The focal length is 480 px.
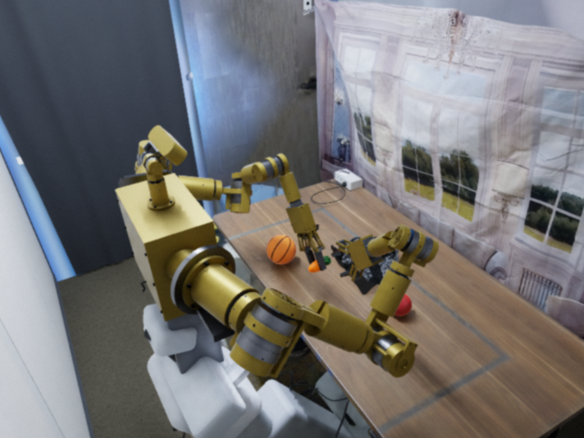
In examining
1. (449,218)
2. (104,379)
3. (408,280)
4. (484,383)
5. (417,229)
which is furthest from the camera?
(104,379)

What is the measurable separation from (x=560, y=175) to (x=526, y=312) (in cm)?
46.8

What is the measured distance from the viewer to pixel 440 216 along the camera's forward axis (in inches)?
75.57

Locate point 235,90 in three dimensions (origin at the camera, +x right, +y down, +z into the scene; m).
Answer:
(-0.382, -0.871, 3.285)

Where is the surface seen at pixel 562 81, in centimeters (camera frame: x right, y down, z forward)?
(72.7, -36.9, 130.7)

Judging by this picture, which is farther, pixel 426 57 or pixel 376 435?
pixel 426 57

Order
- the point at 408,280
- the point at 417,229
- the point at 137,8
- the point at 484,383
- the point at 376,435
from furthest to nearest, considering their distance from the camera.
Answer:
the point at 137,8 > the point at 417,229 > the point at 484,383 > the point at 376,435 > the point at 408,280

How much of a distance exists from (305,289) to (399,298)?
0.604 metres

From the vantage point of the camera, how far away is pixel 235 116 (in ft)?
11.058

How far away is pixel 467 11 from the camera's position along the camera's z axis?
2.396 metres

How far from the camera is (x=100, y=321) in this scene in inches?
114.04

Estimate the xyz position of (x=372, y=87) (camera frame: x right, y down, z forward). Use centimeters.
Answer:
(32.7, -53.3, 196.2)

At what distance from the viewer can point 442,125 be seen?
1.686 meters

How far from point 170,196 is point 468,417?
0.994 metres

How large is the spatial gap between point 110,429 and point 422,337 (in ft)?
5.297

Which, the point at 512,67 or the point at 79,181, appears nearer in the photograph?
the point at 512,67

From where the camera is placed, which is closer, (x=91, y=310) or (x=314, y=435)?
(x=314, y=435)

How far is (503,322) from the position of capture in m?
1.566

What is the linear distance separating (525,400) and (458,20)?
46.66 inches

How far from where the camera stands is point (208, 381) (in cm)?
139.5

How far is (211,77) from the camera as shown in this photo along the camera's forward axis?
10.359ft

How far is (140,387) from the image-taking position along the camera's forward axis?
246.7 cm

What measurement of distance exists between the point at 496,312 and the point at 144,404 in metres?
1.735
